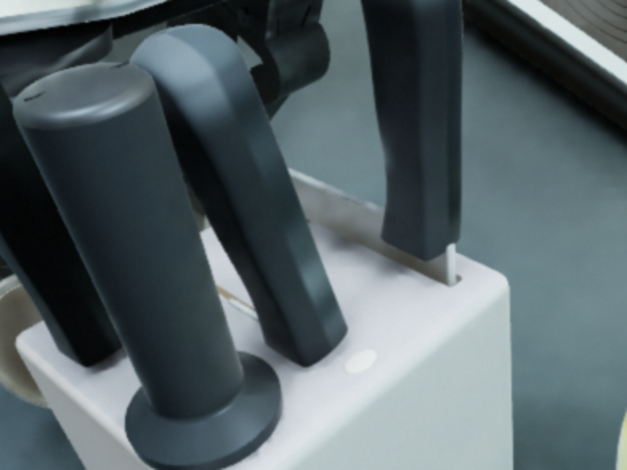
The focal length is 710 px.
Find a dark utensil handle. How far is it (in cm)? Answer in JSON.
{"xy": [406, 101], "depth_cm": 11.2}
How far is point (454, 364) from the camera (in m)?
0.133
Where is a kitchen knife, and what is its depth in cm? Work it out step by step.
Pixel: (307, 332)
Endpoints: (173, 27), (312, 365)
Apparent span = sqrt((312 - 173)**2 + (365 - 27)**2) = 365 px
Real span ~ 5.5 cm
Distance from the camera = focal length * real span / apparent span = 710 * 5.5 / 365 = 10.7 cm
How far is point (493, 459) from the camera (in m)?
0.161
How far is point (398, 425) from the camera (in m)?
0.127
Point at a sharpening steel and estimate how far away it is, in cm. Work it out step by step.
Pixel: (153, 310)
Endpoints: (82, 65), (223, 468)
Apparent span = sqrt((223 - 82)**2 + (468 - 65)**2) = 427 px
Real span ~ 5.7 cm
Distance from the camera = focal length * real span / apparent span = 710 * 5.7 / 427 = 9.5 cm
